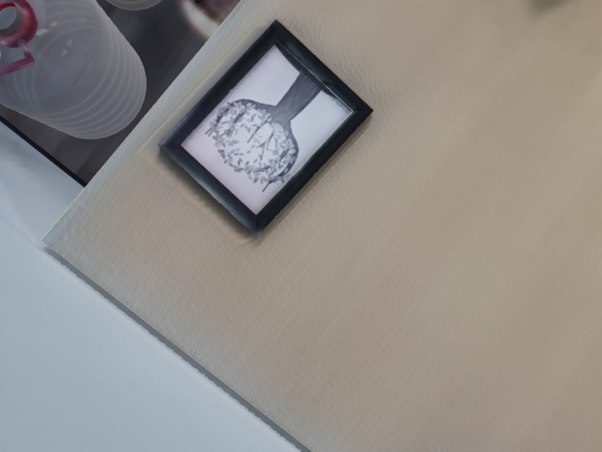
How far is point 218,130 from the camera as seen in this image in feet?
2.540

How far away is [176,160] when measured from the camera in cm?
76.5

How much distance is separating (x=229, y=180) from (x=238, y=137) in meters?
0.052

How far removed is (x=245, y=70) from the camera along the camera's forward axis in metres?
0.768

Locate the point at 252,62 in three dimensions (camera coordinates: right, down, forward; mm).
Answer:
(-57, -193, 768)

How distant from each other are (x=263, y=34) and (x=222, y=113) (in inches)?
4.14

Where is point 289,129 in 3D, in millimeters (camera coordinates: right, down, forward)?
(-14, -115, 778)

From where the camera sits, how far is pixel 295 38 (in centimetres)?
77.1

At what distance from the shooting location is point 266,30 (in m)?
0.769

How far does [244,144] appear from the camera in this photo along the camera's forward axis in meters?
0.776

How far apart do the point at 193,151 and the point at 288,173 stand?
0.117m

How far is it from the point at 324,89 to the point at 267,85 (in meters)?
0.068

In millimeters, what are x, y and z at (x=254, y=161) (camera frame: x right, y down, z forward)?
(-56, -77, 776)

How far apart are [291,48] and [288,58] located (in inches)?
0.51

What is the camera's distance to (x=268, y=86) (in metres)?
0.777

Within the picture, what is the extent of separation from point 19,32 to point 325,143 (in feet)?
1.879

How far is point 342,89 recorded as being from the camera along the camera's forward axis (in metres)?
0.774

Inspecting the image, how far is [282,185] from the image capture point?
778mm
